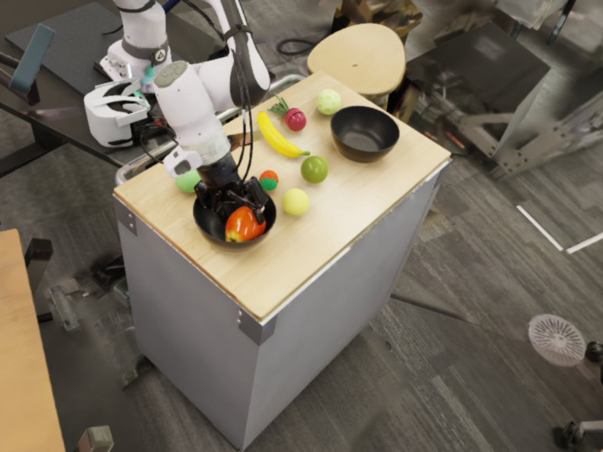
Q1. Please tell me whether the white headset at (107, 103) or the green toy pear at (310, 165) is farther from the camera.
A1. white headset

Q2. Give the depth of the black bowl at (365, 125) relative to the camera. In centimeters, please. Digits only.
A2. 151

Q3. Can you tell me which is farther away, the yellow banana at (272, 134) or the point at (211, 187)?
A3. yellow banana at (272, 134)

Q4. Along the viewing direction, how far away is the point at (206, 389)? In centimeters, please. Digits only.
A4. 159

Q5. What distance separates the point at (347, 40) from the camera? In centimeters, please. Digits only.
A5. 199

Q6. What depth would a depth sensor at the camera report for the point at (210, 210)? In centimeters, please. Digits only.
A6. 126

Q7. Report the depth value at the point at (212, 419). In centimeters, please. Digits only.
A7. 169

